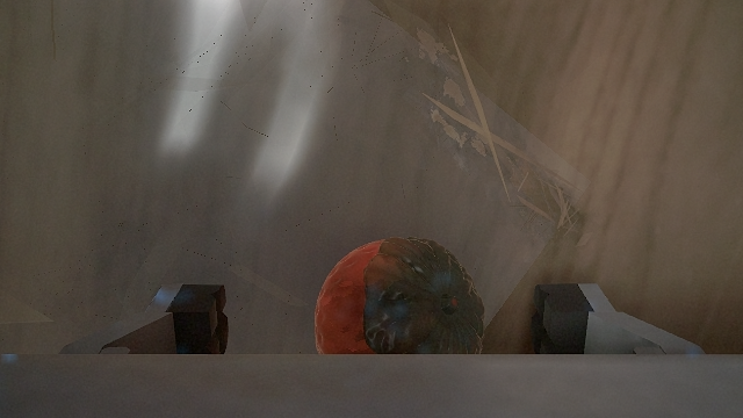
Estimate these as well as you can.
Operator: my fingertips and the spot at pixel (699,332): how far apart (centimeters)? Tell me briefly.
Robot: 9.8 cm.
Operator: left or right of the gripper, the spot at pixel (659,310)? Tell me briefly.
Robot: The spot at pixel (659,310)? right.
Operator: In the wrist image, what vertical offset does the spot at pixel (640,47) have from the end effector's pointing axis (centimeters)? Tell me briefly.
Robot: A correction of 6.1 cm up.
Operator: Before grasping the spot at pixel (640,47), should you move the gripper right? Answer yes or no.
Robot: Yes
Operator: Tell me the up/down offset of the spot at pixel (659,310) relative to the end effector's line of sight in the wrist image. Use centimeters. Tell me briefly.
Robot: Should be 1.3 cm down.
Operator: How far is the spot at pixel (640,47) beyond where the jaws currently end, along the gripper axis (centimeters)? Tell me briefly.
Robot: Around 2.5 cm to go.
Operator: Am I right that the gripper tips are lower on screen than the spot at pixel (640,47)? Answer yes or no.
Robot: Yes.
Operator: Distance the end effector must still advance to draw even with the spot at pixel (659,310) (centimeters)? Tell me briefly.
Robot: Still 2.2 cm.
